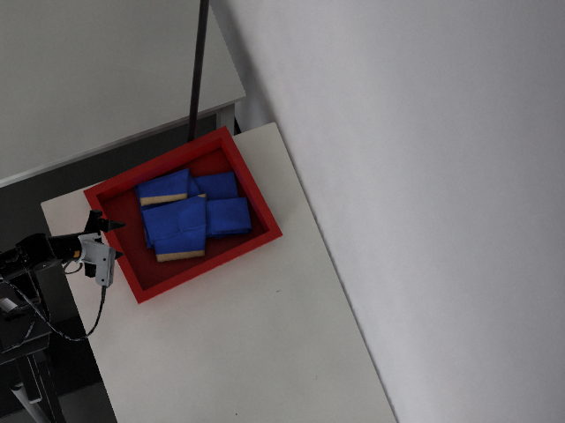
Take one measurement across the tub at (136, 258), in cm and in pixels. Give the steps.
Actual span ≈ 29.6 cm
Edges: (156, 157), (210, 270)
Span in pixels = √((210 − 156)² + (270 − 157)²) = 125 px
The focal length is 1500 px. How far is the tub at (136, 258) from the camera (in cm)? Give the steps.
Distance = focal length × actual span ÷ span in pixels = 1500 × 29.6 ÷ 125 = 355.2 cm
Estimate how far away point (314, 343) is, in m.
3.433
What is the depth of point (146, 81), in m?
3.587
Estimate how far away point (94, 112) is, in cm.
356.0
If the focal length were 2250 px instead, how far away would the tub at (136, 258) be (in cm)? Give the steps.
Distance = focal length × actual span ÷ span in pixels = 2250 × 29.6 ÷ 125 = 532.8 cm
